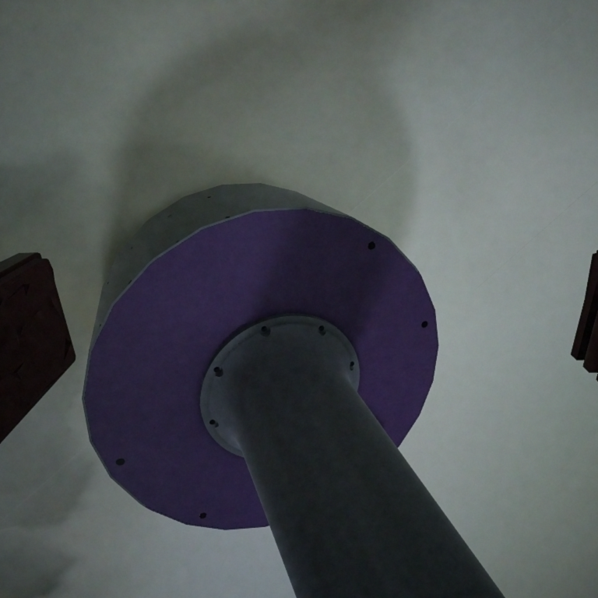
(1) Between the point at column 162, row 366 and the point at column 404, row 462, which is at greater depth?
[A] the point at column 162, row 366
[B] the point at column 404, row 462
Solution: [A]
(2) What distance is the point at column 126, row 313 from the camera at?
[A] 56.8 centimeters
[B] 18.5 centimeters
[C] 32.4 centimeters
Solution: [A]
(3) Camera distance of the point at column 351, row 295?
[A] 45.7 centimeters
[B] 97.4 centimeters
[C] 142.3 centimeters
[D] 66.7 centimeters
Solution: [D]
